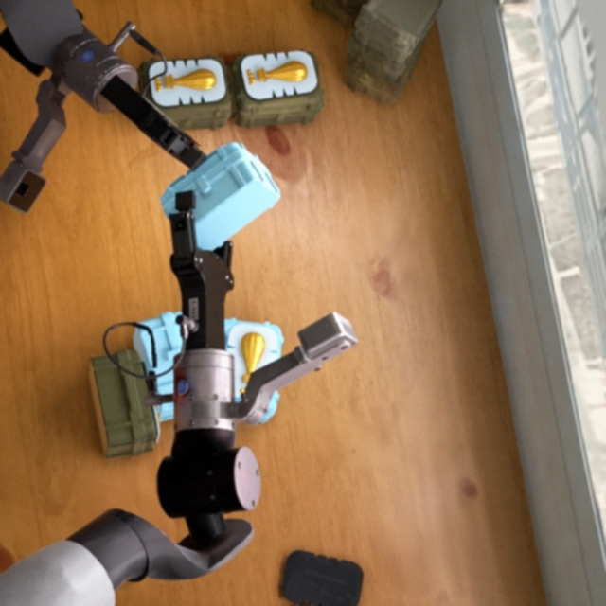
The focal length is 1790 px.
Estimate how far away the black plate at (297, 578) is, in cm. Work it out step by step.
Physical size ≈ 8.0 cm
Opposite edges: (283, 573), (361, 587)
Size in pixels = √((361 − 283)² + (587 − 573)²) = 79 px
Depth = focal length × physical size / size in pixels = 1790 × 8.0 / 79 = 181.3 cm
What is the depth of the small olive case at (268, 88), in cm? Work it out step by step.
Physical size ≈ 9.7 cm
Opposite edges: (231, 91), (320, 85)
Size in pixels = √((320 − 231)² + (91 − 85)²) = 89 px
Depth = focal length × physical size / size in pixels = 1790 × 9.7 / 89 = 195.1 cm
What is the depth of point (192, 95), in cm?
190.0
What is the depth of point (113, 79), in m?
1.75
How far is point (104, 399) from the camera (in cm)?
175.4
